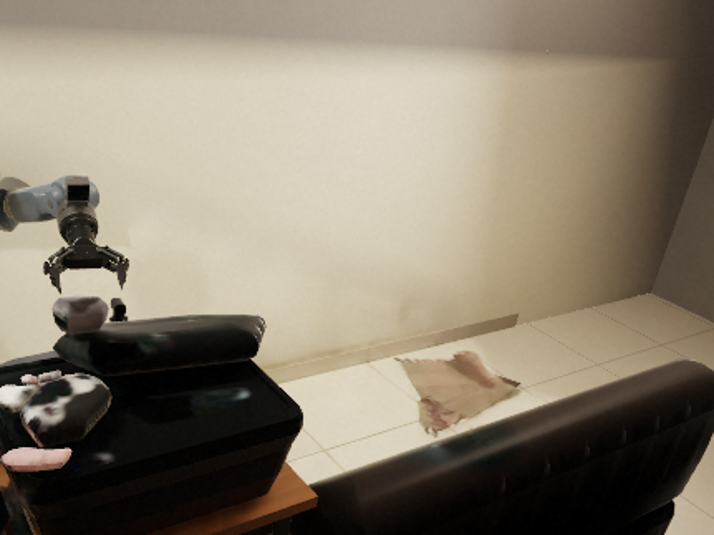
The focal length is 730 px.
Please report the distance between the lens and the black bag at (106, 358). I need it in cm. Leave out the unit. 89
Tell me if the spot at (85, 78) is beyond 500 cm from the camera. True or false? false
Which is farther out, the spot at (206, 401) or the spot at (169, 103)? spot at (169, 103)
For this image, determine the depth of the spot at (290, 413). I need it in cm. Leave out the unit. 92
is the spot at (27, 146) closer than 160 cm to the camera
True or false? false
How far away from the viewer does the spot at (135, 65) sit, in cm? Leave out the unit. 210
What is the distance between the camera and the spot at (40, 138), in cm? Leave out the unit. 202
